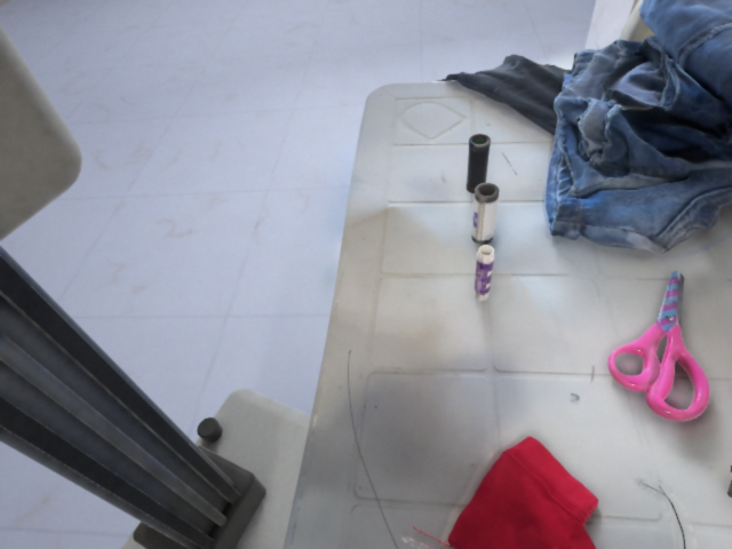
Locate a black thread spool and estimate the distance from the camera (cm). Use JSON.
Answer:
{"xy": [480, 145], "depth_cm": 42.9}

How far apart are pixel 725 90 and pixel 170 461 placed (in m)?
0.68

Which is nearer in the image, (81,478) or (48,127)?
(48,127)

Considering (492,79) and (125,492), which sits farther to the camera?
(492,79)

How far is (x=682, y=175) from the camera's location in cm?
40.2

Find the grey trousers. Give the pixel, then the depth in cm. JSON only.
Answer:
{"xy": [547, 80], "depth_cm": 55.2}

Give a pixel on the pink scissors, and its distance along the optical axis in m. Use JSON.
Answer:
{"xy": [659, 387], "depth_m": 0.315}

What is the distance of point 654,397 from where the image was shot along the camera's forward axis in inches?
12.25

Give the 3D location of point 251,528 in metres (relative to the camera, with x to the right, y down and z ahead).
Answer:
(-0.190, 0.421, 0.779)

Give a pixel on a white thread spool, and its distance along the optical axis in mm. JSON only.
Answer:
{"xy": [484, 237], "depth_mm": 421}

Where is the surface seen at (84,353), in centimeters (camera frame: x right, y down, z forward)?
(-24.3, 6.9, 40.6)

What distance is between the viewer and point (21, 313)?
363 millimetres

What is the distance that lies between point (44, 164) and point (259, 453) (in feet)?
2.44

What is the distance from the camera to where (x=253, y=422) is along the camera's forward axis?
2.963 ft

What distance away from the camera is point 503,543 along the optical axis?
271mm

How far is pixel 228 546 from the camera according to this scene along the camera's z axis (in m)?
0.73

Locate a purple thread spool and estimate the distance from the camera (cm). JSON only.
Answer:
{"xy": [480, 279], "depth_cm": 36.8}

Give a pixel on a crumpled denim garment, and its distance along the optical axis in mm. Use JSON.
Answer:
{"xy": [629, 150], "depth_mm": 410}

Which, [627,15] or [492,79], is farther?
[627,15]

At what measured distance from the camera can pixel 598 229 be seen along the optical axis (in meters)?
0.40

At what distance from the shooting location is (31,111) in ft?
0.70

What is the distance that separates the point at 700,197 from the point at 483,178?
17.8cm

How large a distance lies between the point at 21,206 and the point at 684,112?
1.564ft
